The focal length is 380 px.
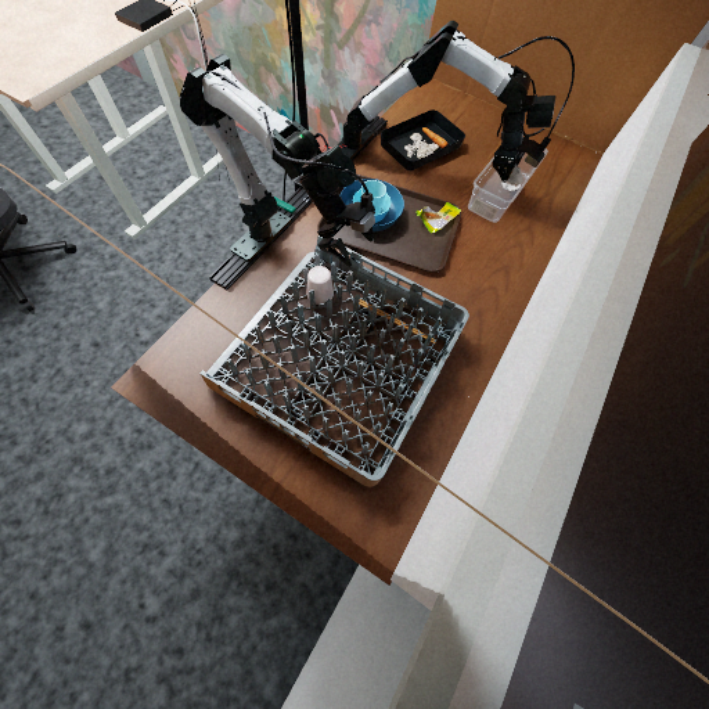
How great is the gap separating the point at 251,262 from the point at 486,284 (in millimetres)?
699

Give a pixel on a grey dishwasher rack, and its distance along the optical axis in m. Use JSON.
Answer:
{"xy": [443, 312], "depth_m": 1.016}

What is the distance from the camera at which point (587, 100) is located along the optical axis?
1.321m

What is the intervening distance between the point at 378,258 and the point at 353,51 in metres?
1.190

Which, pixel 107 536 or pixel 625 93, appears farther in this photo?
pixel 107 536

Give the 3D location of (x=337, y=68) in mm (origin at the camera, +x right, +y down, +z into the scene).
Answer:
(-82, -1356, 1786)

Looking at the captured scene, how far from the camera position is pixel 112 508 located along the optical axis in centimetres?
148.4

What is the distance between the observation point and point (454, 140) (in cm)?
139.4

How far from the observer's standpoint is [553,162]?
1.382 m

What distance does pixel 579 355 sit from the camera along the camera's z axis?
24.51 inches

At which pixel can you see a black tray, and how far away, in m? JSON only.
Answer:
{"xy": [453, 136], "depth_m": 1.391}

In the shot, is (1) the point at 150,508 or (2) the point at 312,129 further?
(2) the point at 312,129

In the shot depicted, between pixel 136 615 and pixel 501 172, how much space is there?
6.410ft

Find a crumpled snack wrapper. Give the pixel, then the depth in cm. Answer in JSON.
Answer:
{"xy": [441, 218], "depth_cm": 121.1}

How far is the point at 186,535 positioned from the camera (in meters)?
1.461

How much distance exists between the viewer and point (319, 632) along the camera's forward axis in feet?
4.449

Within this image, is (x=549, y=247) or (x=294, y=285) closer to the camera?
(x=294, y=285)

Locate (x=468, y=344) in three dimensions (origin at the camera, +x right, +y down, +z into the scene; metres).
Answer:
(0.314, -0.029, 1.034)

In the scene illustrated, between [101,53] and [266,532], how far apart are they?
6.458 feet

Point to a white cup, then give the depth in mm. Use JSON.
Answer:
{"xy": [324, 280], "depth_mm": 968}

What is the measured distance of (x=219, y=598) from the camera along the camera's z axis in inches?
54.32
